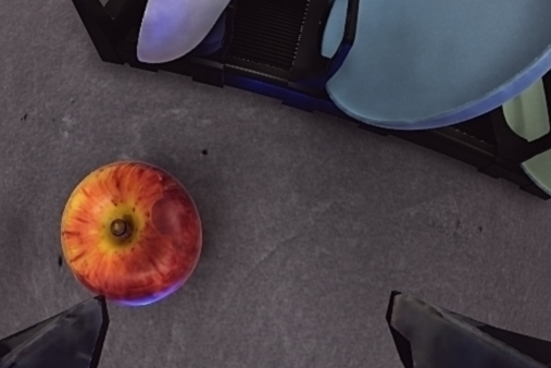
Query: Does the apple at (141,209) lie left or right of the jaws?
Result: left
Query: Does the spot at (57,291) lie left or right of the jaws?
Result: left
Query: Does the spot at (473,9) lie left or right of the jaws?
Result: right
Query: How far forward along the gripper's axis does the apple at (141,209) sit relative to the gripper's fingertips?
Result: about 2.3 inches
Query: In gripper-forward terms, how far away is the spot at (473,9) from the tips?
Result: about 2.5 inches
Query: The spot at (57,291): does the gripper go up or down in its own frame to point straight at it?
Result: down
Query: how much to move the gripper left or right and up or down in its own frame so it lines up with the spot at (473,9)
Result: 4.9 inches to the right, 4.8 inches up
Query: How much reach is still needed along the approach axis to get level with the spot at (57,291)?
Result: about 3.6 inches
